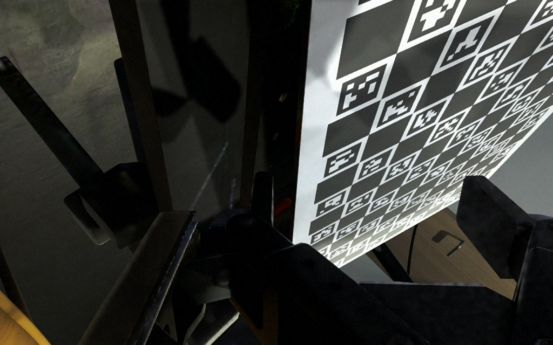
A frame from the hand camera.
> The spot at pixel (137, 49) — depth (cm)?
Approximately 11.5cm
> Range to the spot at pixel (540, 293) (cm)?
Approximately 8.2cm
> Need the closer of the spot at pixel (140, 137) and the spot at pixel (206, 293) to the camera.
The spot at pixel (206, 293)
> What's the depth of the spot at pixel (48, 342) in this frame (cm)?
Approximately 27.9cm
> From the viewpoint of this shot, is the spot at pixel (125, 173) under 10cm away?
No
